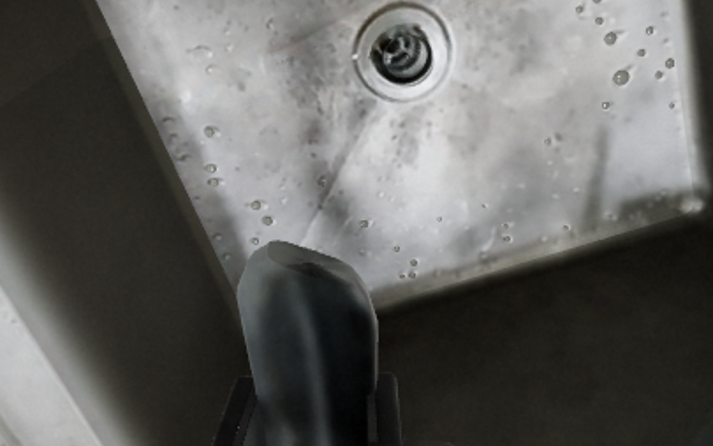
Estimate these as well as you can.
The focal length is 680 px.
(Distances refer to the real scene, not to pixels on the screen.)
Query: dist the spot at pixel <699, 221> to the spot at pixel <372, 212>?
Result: From the spot at pixel <699, 221> to the spot at pixel <372, 212> it is 12.5 in.
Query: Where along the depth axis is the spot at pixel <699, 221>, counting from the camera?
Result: The spot at pixel <699, 221> is at a depth of 26.2 in.
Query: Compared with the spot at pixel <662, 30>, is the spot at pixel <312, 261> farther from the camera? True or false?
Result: False.
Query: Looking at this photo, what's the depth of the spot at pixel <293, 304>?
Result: The distance between the lens and the spot at pixel <293, 304> is 5.4 in.
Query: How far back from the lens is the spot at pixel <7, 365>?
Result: The camera depth at the spot at pixel <7, 365> is 14.5 in.
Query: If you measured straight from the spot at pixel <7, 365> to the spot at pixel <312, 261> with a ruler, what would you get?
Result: The vector from the spot at pixel <7, 365> to the spot at pixel <312, 261> has a length of 11.7 in.
